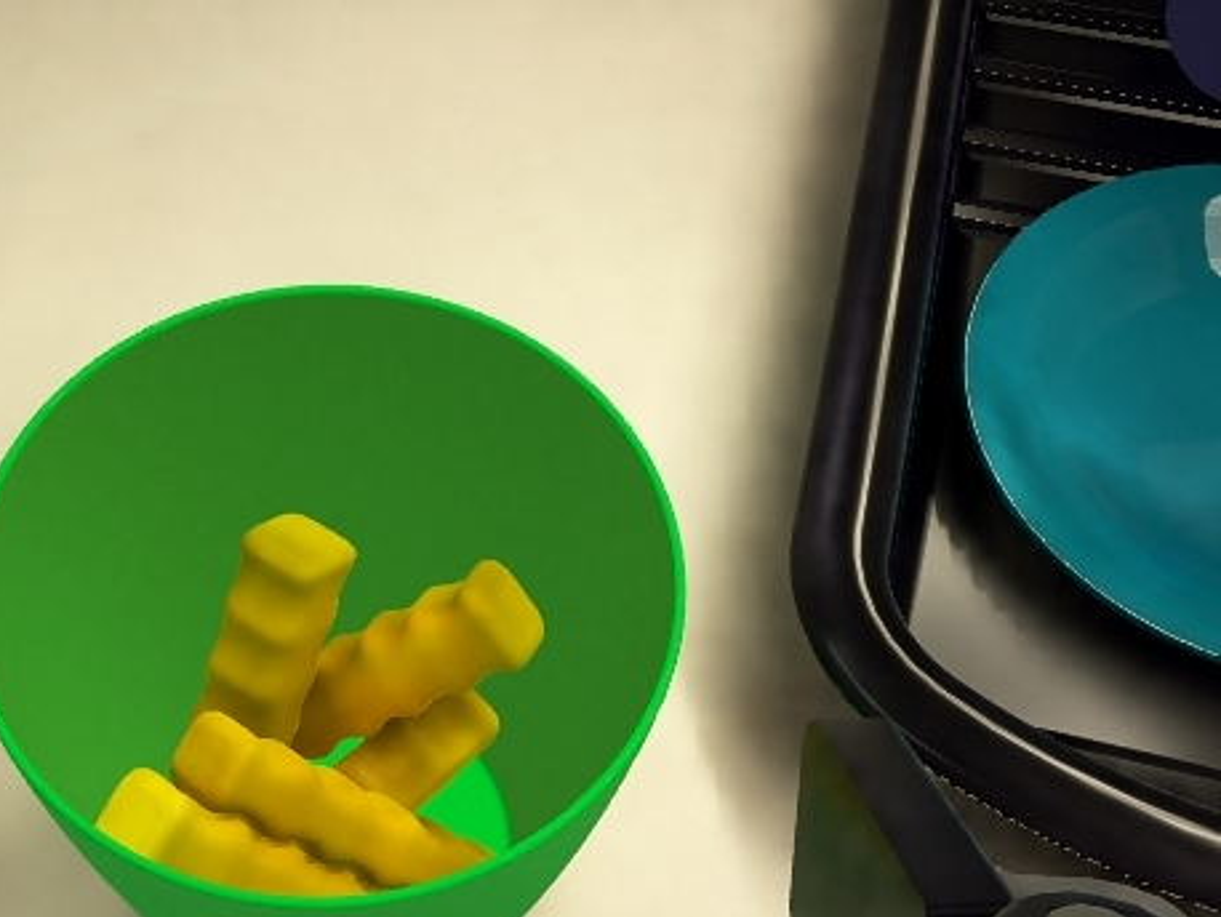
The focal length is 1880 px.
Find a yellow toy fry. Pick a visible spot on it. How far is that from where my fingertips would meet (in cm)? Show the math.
Where the fingertips would meet: at (305, 767), depth ≈ 17.2 cm
Yellow toy fry: at (382, 667), depth ≈ 24.8 cm
Forward = object depth - fingertip depth = 24.8 - 17.2 = 7.6 cm
Right of the fingertips ≈ 0.8 cm
Down from the fingertips ≈ -0.8 cm
Straight-line distance = sqrt(forward^2 + right^2 + down^2) = sqrt(7.6^2 + 0.8^2 + (-0.8)^2) = 7.7 cm
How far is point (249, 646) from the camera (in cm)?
24.4
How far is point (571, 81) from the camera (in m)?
0.344
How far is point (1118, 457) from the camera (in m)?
0.295
